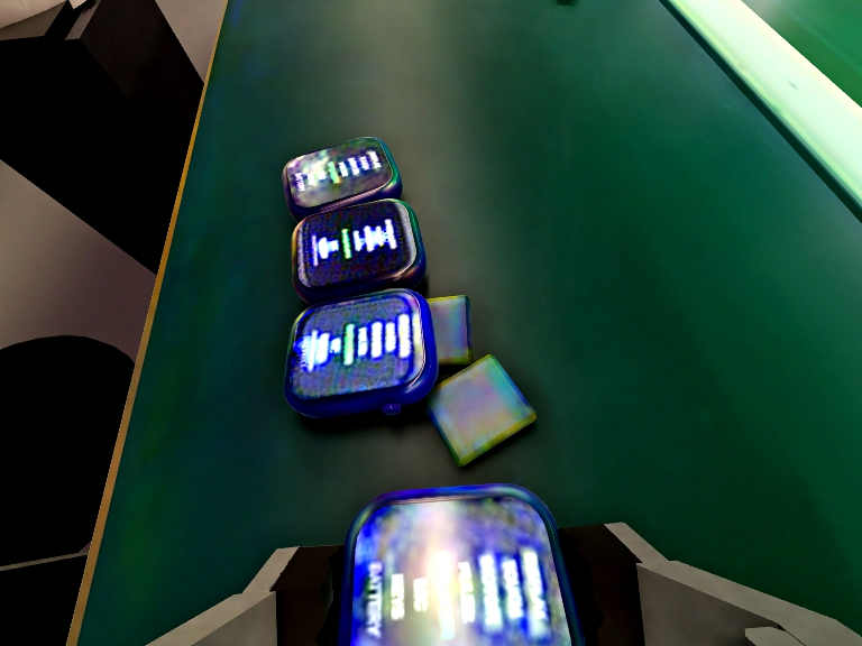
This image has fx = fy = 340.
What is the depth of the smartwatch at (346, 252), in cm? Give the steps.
Real size ≈ 4.9 cm
Edges: (292, 261), (423, 240)
Size in the image = sqrt((423 - 292)^2 + (261 - 240)^2) = 133 px
Distance from the camera = focal length * real size / size in the image = 340 * 4.9 / 133 = 12.5 cm
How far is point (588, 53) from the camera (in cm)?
20.8
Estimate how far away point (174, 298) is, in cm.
14.0
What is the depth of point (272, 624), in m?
0.06
